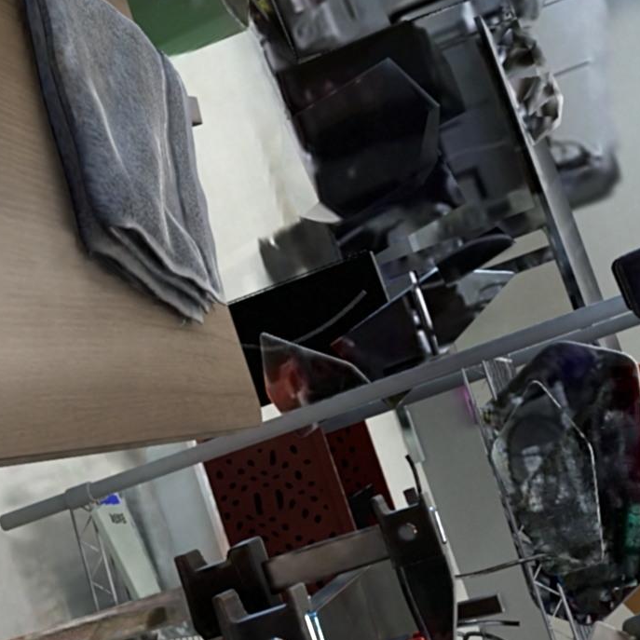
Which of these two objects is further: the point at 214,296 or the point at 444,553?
the point at 214,296

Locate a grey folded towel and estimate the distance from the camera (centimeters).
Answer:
[144, 188], 69.7 centimeters

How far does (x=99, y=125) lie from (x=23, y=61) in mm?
51

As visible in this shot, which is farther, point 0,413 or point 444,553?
point 444,553

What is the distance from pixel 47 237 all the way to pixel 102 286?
5.2 centimetres

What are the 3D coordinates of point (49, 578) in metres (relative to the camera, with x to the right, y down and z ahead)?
(-0.407, 0.389, 2.089)

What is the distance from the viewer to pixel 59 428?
57.7cm

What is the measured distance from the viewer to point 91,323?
2.133ft

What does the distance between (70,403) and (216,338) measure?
0.773ft

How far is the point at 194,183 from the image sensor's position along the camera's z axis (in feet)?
2.68

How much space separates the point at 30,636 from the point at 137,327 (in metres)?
0.18

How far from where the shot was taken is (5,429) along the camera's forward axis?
53.1cm

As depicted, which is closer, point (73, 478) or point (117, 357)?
point (117, 357)

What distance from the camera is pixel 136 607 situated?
72.6 centimetres

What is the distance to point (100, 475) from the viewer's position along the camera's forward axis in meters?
2.40

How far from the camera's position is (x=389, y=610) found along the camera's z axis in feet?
2.38

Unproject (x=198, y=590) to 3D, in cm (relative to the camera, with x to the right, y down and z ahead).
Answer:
(-6.2, 13.8, 71.0)

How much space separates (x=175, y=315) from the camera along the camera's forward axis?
30.29 inches
